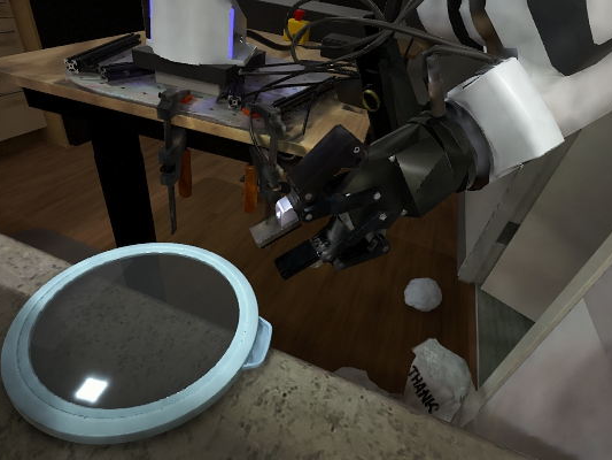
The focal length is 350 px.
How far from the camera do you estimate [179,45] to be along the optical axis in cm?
56.0

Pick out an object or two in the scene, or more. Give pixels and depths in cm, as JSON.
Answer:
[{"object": "lid", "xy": [157, 367], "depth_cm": 25.1}]

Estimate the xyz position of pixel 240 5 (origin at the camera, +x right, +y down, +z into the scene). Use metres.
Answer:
(-0.224, -0.764, 1.188)

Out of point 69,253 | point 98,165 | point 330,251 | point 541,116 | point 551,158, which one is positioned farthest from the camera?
point 69,253

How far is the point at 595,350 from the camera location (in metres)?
0.49

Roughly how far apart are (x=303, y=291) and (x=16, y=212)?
4.675ft

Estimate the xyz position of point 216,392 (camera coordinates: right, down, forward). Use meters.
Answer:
(-0.063, 0.113, 0.243)

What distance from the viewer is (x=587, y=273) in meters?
0.55

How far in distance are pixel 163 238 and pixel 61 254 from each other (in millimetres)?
409

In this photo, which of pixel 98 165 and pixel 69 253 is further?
pixel 69 253

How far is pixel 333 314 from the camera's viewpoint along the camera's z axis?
1445mm

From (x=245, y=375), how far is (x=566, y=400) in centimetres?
51.2

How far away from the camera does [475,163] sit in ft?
0.90

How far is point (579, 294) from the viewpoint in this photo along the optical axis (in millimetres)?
559

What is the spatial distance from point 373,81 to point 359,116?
353 millimetres

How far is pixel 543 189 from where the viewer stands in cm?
139.2

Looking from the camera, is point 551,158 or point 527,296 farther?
point 527,296

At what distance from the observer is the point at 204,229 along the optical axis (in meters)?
1.76
